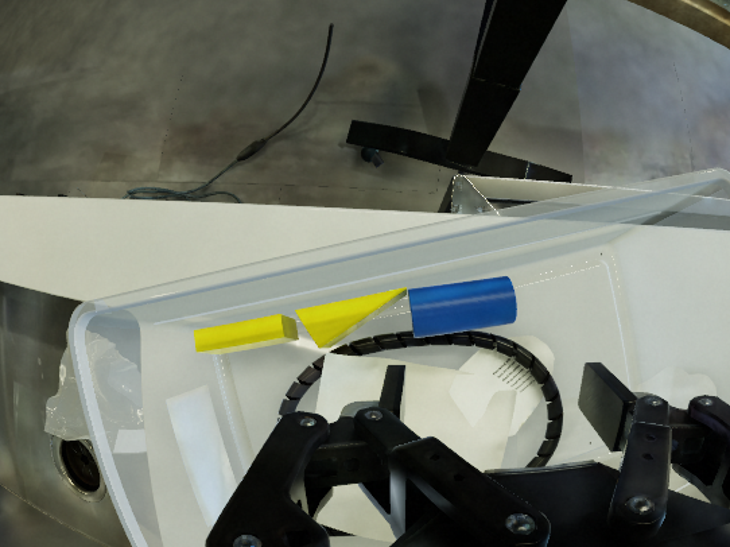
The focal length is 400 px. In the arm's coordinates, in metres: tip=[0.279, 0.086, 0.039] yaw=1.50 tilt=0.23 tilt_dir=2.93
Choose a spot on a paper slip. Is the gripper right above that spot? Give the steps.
Paper slip: at (466, 395)
Spot straight below the gripper: (464, 349)
Offset right in the image ≈ 0.003 m
Offset up in the image ≈ -0.029 m
Image right, in the arm's axes = (cos(yaw), sin(yaw)) = (cos(1.50), sin(1.50)) = (0.071, 0.997)
Image up, in the arm's axes = (-sin(yaw), cos(yaw)) = (-0.997, 0.071)
Move = offset right × image right + offset up × image up = 0.003 × (0.071, 0.997) + (-0.029) × (-0.997, 0.071) = (0.029, 0.001) m
Goal = tip + move = (0.279, 0.086) + (0.029, 0.001) = (0.308, 0.087) m
Distance to move = √(0.029² + 0.001²) = 0.029 m
Lined up (within 0.02 m)? 0.029 ≥ 0.02, so no
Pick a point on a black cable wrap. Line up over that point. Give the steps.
Black cable wrap: at (389, 338)
Spot straight below the gripper: (464, 349)
Offset right in the image ≈ -0.046 m
Offset up in the image ≈ 0.008 m
Image right, in the arm's axes = (cos(yaw), sin(yaw)) = (cos(1.50), sin(1.50)) = (0.071, 0.997)
Image up, in the arm's axes = (-sin(yaw), cos(yaw)) = (-0.997, 0.071)
Move = offset right × image right + offset up × image up = -0.046 × (0.071, 0.997) + 0.008 × (-0.997, 0.071) = (-0.011, -0.045) m
Goal = tip + move = (0.279, 0.086) + (-0.011, -0.045) = (0.268, 0.041) m
Distance to move = √((-0.011)² + (-0.045)²) = 0.046 m
Already lined up (within 0.02 m)? 0.046 ≥ 0.02, so no
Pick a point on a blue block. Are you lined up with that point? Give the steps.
Blue block: at (466, 297)
Spot straight below the gripper: (464, 349)
Offset right in the image ≈ -0.003 m
Offset up in the image ≈ 0.034 m
Image right, in the arm's axes = (cos(yaw), sin(yaw)) = (cos(1.50), sin(1.50)) = (0.071, 0.997)
Image up, in the arm's axes = (-sin(yaw), cos(yaw)) = (-0.997, 0.071)
Move = offset right × image right + offset up × image up = -0.003 × (0.071, 0.997) + 0.034 × (-0.997, 0.071) = (-0.034, -0.001) m
Goal = tip + move = (0.279, 0.086) + (-0.034, -0.001) = (0.245, 0.085) m
Distance to move = √((-0.034)² + (-0.001)²) = 0.034 m
Lined up (within 0.02 m)? 0.034 ≥ 0.02, so no
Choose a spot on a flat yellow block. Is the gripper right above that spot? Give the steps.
Flat yellow block: at (282, 324)
Spot straight below the gripper: (464, 349)
Offset right in the image ≈ -0.106 m
Offset up in the image ≈ 0.015 m
Image right, in the arm's axes = (cos(yaw), sin(yaw)) = (cos(1.50), sin(1.50)) = (0.071, 0.997)
Image up, in the arm's axes = (-sin(yaw), cos(yaw)) = (-0.997, 0.071)
Move = offset right × image right + offset up × image up = -0.106 × (0.071, 0.997) + 0.015 × (-0.997, 0.071) = (-0.022, -0.105) m
Goal = tip + move = (0.279, 0.086) + (-0.022, -0.105) = (0.257, -0.019) m
Distance to move = √((-0.022)² + (-0.105)²) = 0.107 m
Lined up (within 0.02 m)? 0.107 ≥ 0.02, so no
